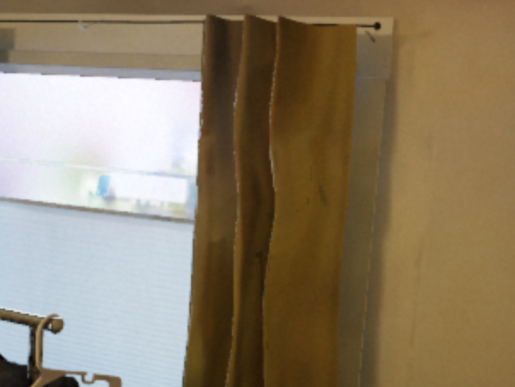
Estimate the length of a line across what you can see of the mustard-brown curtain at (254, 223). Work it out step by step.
True size ~ 45.9 cm
Edges: (194, 220), (344, 229)
Size in pixels = sqrt((344 - 194)**2 + (229 - 220)**2) = 150 px
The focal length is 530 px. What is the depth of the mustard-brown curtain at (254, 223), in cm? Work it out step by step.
Depth = focal length * true size / size in pixels = 530 * 45.9 / 150 = 162.2 cm
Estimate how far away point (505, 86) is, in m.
1.61
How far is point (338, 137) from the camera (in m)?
1.57
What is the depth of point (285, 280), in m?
1.60
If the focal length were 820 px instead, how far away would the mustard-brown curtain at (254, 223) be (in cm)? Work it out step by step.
Depth = focal length * true size / size in pixels = 820 * 45.9 / 150 = 250.9 cm
